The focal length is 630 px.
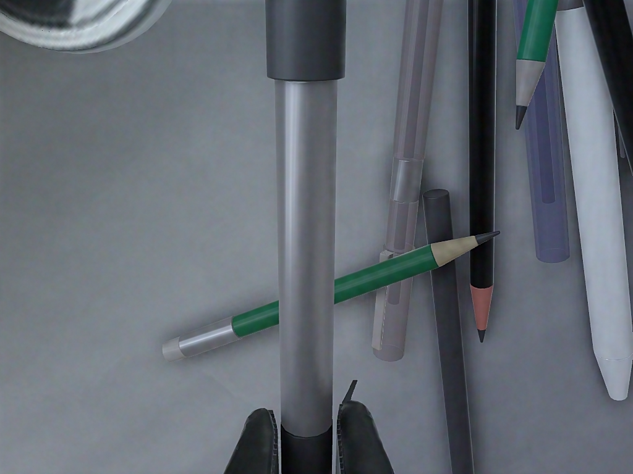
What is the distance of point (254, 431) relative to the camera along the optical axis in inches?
3.68

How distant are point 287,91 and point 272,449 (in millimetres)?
50

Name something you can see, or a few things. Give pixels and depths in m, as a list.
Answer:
- black pencil (478, 80): 0.155 m
- green pencil (354, 281): 0.172 m
- clear pen (404, 187): 0.166 m

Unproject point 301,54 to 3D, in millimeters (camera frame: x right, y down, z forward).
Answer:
(-2, -22, 77)

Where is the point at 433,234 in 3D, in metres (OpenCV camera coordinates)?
(0.032, -0.001, 0.174)

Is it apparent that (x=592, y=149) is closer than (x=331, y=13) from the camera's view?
No

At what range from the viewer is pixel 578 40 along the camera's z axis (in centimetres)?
15.0

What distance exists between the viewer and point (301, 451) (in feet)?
0.322

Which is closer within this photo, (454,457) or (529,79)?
(529,79)

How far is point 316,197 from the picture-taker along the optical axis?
3.31 inches

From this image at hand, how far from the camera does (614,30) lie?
0.464 ft

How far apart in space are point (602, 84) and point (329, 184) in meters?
0.101

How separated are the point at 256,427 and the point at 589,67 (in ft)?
0.384

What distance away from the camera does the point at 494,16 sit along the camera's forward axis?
0.149m

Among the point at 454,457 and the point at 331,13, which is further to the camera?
the point at 454,457

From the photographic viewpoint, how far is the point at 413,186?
0.167m

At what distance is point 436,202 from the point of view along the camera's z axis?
169 millimetres
